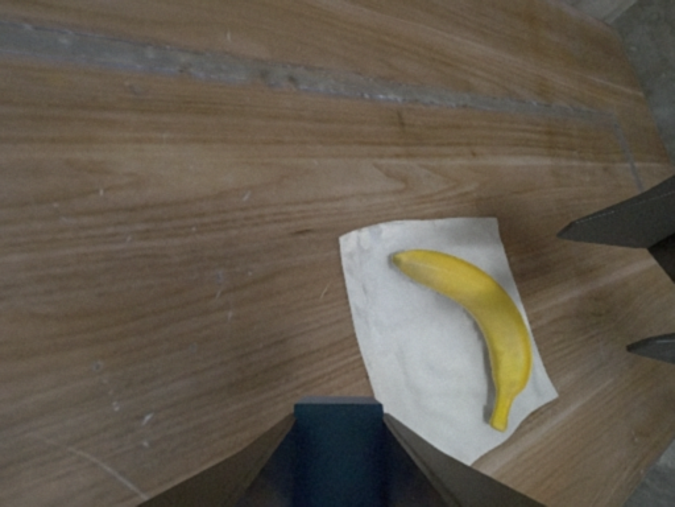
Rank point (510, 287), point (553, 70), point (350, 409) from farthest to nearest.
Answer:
1. point (553, 70)
2. point (510, 287)
3. point (350, 409)

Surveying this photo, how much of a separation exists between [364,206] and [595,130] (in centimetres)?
52.5

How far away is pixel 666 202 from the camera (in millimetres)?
169

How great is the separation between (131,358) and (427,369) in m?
0.21

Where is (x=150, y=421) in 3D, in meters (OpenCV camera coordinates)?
(-0.100, 0.090, 0.170)

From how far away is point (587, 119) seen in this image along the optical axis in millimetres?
537

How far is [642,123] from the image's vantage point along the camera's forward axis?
666 millimetres

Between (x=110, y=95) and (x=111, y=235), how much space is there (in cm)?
9.2

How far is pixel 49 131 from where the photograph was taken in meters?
0.18

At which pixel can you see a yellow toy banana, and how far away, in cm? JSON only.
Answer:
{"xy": [496, 332], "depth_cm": 27.2}

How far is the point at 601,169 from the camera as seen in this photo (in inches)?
20.29

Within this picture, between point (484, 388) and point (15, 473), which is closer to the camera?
point (15, 473)

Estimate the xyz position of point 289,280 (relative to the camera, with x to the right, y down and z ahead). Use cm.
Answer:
(-3.4, 1.9, 22.5)

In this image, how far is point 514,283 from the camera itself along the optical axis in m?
0.34

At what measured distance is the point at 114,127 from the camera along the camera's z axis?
197mm

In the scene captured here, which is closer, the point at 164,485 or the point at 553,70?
the point at 164,485

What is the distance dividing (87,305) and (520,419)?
0.35 metres

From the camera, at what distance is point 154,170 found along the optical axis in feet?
0.66
